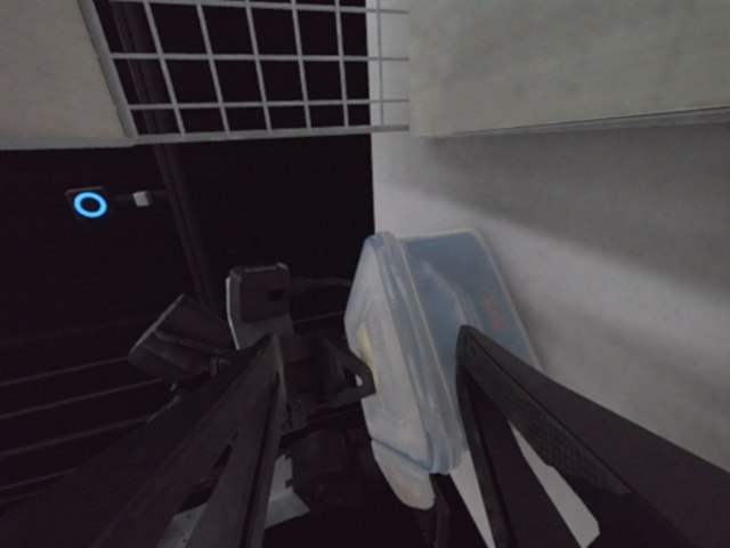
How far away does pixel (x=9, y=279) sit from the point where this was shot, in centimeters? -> 97.4 cm
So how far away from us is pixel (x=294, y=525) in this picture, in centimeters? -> 112.9 cm
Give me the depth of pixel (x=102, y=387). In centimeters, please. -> 115.4 cm
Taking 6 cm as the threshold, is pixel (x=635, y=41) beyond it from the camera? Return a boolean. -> true
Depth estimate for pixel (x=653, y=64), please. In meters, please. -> 0.075 m
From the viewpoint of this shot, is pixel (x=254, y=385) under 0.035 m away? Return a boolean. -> false
